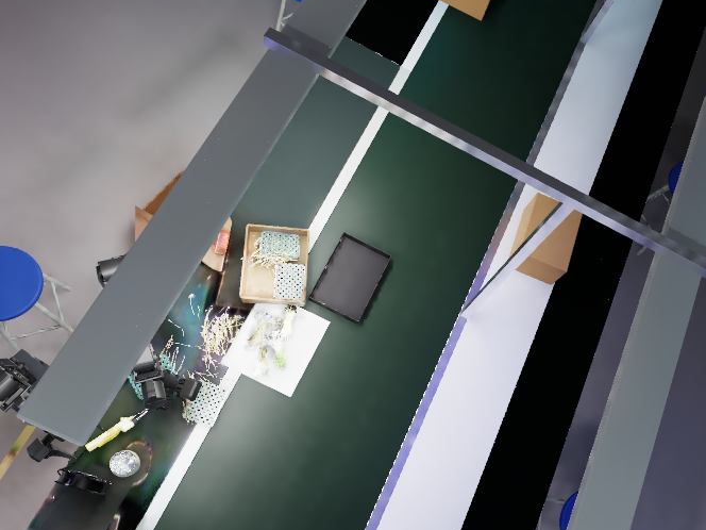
1. Can I get the width of the black tray at (346, 268), in m?
0.19
2. What's the depth of the black tray at (346, 268) in this frame, in m?
2.05
3. Estimate how far from the lens the light brown box at (255, 282) is. (in m)
1.96
